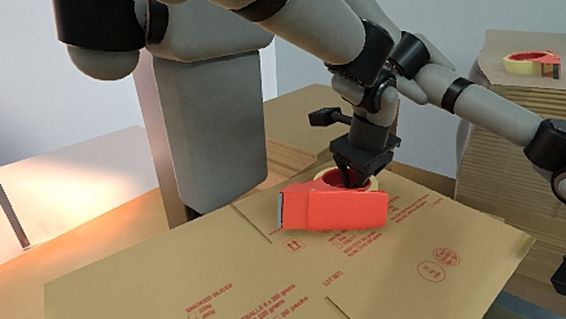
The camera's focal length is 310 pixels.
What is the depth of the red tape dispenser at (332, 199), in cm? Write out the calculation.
Actual size ≈ 15.5 cm
Endpoints: (277, 199), (388, 199)
Size in the image = 388 − 277 = 111 px
Distance from the camera = focal length × actual size ÷ size in the image = 310 × 15.5 ÷ 111 = 43.3 cm
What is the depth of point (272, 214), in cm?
48.1
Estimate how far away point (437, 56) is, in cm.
56.9
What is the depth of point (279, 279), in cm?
36.5
